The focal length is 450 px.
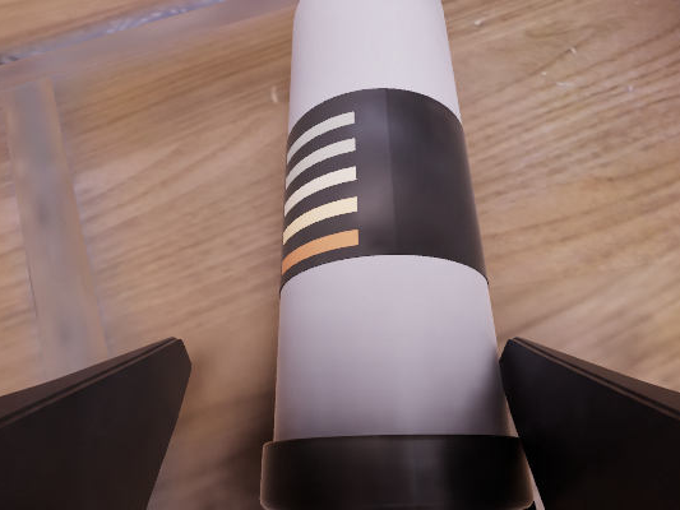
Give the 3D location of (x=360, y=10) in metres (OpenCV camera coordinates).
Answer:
(0.006, -0.075, 0.139)

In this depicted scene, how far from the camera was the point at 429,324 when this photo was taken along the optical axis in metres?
0.097

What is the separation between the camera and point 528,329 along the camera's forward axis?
0.518 feet

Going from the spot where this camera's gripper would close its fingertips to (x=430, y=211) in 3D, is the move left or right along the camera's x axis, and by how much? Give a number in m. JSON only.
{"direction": "right", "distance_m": 0.021}

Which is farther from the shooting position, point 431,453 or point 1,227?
point 1,227

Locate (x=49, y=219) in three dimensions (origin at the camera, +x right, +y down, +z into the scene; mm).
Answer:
(-111, -13, 173)

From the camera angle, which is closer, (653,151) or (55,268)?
(55,268)

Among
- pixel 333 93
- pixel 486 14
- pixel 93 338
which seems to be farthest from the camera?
pixel 486 14

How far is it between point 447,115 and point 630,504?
0.331 ft

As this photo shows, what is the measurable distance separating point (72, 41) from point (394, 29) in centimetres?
16.4

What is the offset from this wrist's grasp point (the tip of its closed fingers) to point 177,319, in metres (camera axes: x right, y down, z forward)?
(-0.057, 0.000, 0.051)

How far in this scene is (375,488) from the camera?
82 millimetres

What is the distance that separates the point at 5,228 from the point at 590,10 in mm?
280

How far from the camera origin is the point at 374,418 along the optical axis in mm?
89

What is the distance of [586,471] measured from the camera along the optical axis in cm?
7.2

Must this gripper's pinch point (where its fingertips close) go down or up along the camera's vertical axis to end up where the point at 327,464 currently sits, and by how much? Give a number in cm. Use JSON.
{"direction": "down", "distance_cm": 1.7}

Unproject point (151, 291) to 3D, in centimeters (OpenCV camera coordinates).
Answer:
(-6.7, 1.3, 16.2)

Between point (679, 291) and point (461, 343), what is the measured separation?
0.118 m

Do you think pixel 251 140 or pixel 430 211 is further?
pixel 251 140

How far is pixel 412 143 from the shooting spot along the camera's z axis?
0.118 meters

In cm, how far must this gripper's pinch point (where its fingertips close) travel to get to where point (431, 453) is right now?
3.1

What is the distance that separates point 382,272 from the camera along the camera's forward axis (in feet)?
0.334

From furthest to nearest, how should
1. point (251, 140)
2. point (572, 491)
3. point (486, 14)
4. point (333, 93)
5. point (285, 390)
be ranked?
point (486, 14) → point (251, 140) → point (333, 93) → point (285, 390) → point (572, 491)

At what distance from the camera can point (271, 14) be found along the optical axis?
22.1cm

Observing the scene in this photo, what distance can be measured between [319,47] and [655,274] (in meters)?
0.145

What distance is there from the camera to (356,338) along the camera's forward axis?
9.7 cm

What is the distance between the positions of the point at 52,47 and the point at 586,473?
0.256 metres
